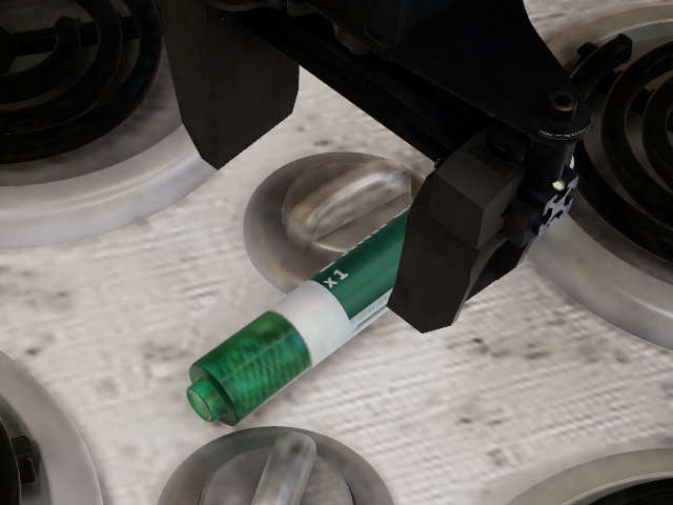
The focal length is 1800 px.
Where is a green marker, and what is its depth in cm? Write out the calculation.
Position in the image: (315, 316)
Edges: (337, 258), (380, 316)
Span in pixels = √((380 - 337)² + (316 - 258)²) = 72 px
True span ≈ 1.7 cm
Distance from the camera = focal length × true span / span in pixels = 1800 × 1.7 / 72 = 42.5 cm
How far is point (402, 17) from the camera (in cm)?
32.4
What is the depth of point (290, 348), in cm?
41.7
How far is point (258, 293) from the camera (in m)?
0.45
